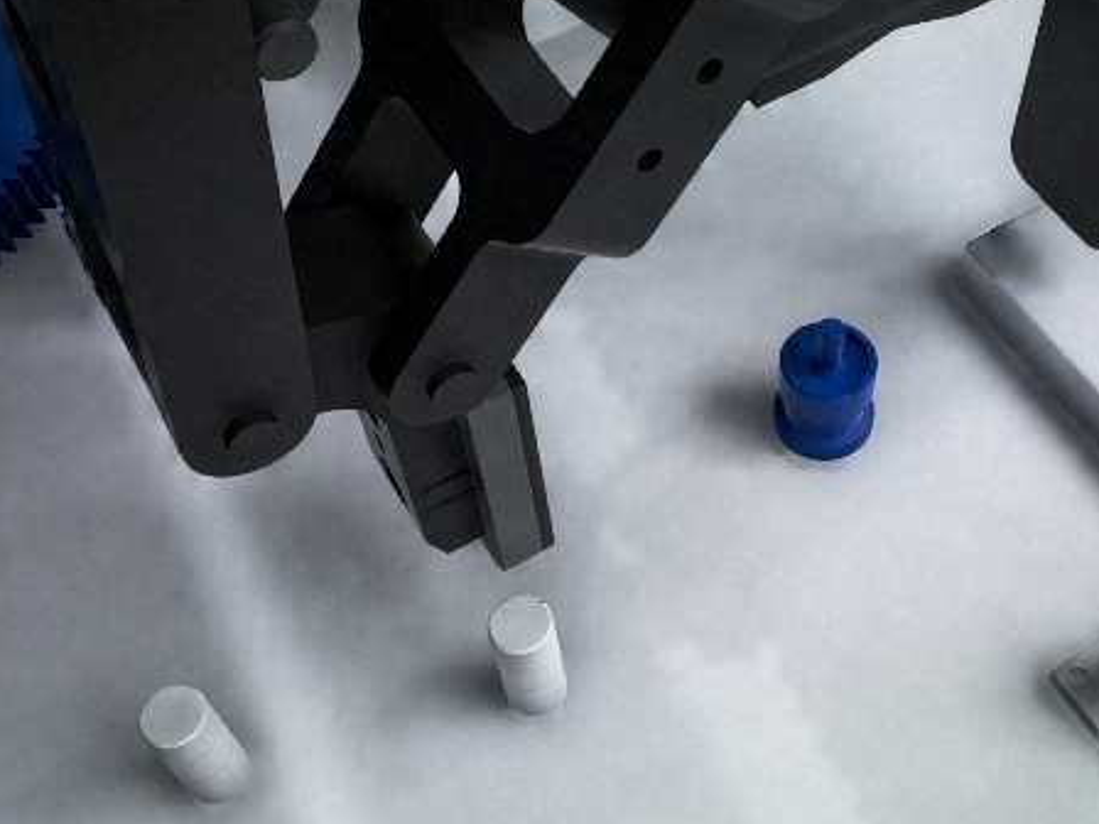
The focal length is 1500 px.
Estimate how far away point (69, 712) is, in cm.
18.7
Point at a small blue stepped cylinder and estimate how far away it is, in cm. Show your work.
Location: (818, 425)
Opposite edges: (777, 386), (873, 391)
Span in the image = √((873 − 777)² + (391 − 386)²) = 96 px
Actual span ≈ 1.3 cm
Distance from the camera = focal length × actual span / span in the image = 1500 × 1.3 / 96 = 20.3 cm
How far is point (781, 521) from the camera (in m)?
0.202
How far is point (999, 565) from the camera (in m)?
0.198
